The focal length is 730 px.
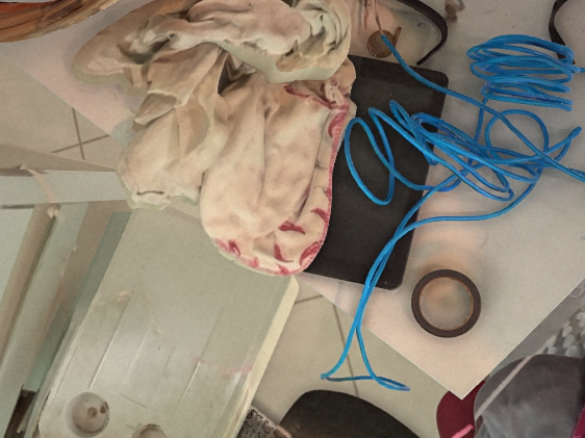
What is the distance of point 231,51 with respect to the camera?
55.6 centimetres

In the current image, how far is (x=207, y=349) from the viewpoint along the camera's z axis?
111.8 centimetres

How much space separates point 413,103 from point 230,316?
1.962 ft

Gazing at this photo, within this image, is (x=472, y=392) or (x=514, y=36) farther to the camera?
(x=472, y=392)

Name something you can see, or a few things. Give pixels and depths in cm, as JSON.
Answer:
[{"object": "beige cloth", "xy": [263, 163], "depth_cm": 59.9}, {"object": "black tape roll", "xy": [477, 308], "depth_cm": 57.3}]

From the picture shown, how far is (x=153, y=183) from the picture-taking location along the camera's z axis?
1.970 ft

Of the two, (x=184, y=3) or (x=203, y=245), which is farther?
(x=203, y=245)

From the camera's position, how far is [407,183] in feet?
1.96

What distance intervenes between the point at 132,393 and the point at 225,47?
73.3 cm

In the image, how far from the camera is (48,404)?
1.16 meters

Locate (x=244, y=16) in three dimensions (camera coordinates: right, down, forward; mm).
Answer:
(-35, -148, 526)

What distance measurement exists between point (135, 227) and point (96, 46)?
58.1cm

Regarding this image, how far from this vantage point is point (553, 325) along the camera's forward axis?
32.45 inches

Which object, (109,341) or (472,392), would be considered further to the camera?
(109,341)

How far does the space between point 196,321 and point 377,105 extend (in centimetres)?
61.4

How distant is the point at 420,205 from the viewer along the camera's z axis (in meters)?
0.59

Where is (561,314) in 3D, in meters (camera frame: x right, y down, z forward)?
(0.305, 0.108, 0.822)

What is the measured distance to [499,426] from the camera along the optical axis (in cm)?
80.1
